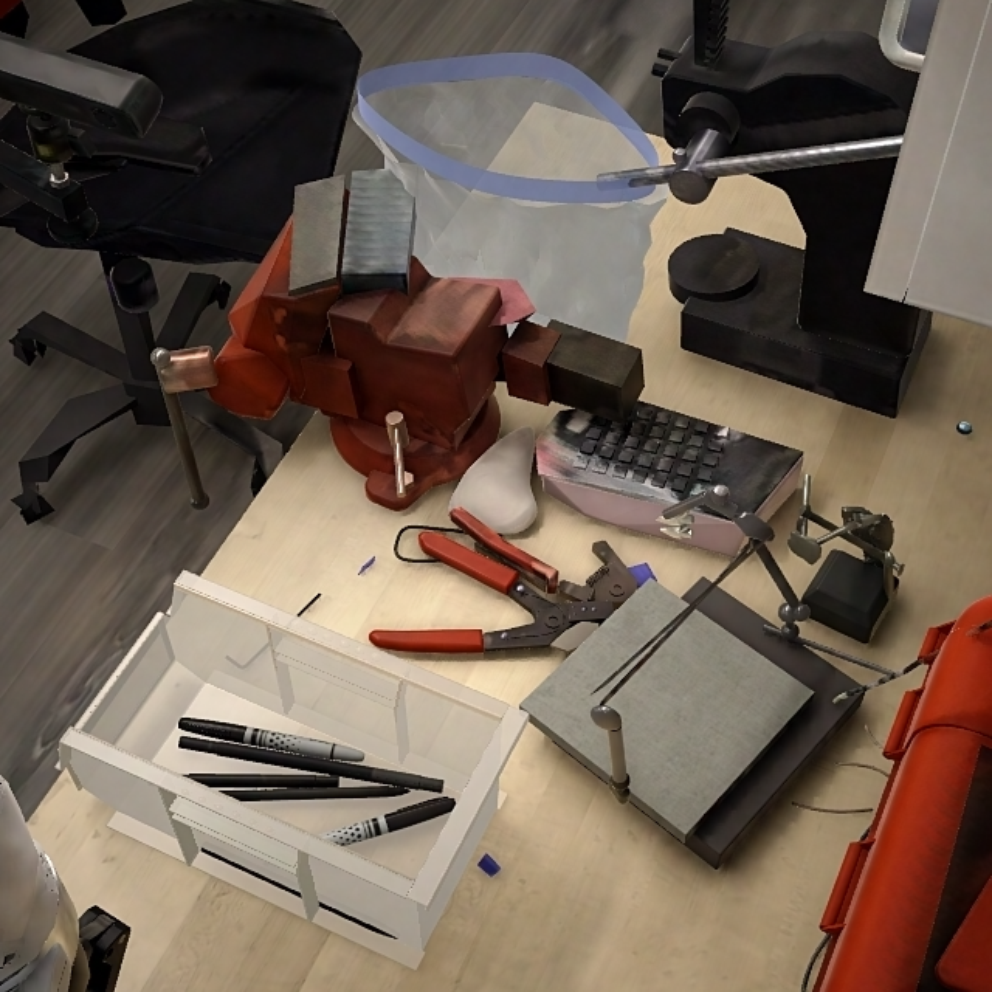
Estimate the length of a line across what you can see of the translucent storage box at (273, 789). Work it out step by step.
True size ~ 19.0 cm
Edge pixels: (229, 884), (345, 635)
Apparent size = sqrt((345 - 229)**2 + (884 - 635)**2) = 275 px
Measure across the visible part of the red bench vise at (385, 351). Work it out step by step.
True size ~ 26.2 cm
Edge pixels: (318, 180), (438, 484)
Apparent size = sqrt((438 - 318)**2 + (484 - 180)**2) = 327 px
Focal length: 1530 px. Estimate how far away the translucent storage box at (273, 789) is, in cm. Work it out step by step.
Depth = focal length * true size / apparent size = 1530 * 19.0 / 275 = 105.7 cm
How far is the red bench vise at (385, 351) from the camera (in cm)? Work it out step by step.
Depth = focal length * true size / apparent size = 1530 * 26.2 / 327 = 122.6 cm
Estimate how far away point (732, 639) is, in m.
1.107
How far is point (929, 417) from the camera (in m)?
1.292
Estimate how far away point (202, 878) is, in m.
1.033
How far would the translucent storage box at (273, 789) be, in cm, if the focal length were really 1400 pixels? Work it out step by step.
Depth = focal length * true size / apparent size = 1400 * 19.0 / 275 = 96.7 cm
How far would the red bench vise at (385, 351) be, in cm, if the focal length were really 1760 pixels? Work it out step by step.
Depth = focal length * true size / apparent size = 1760 * 26.2 / 327 = 141.0 cm
